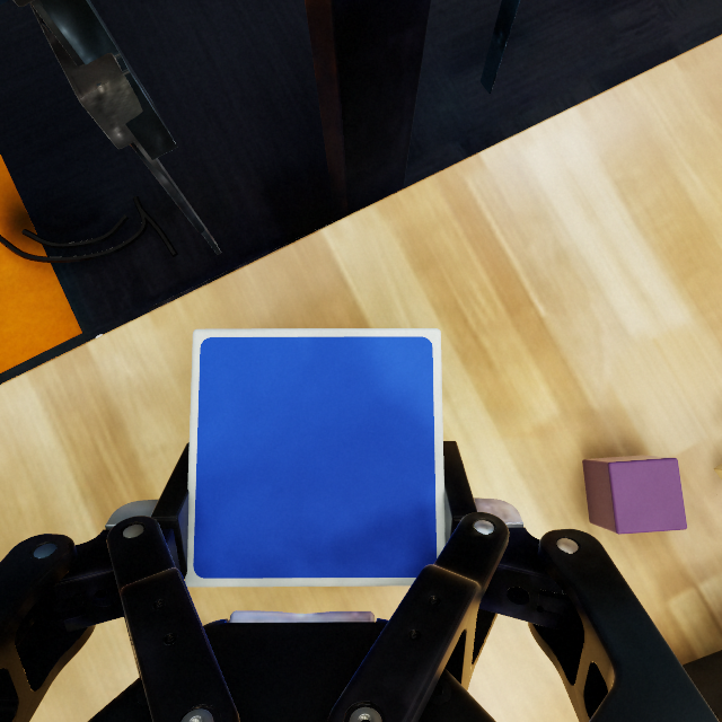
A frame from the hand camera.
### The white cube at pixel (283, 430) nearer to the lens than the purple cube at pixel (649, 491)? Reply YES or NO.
YES

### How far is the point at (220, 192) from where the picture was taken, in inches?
39.2

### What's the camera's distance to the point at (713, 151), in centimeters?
24.1

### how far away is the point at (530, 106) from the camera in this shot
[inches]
40.0

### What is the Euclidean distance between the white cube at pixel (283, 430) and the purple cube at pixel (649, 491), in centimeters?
13.4

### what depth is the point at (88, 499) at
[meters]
0.223

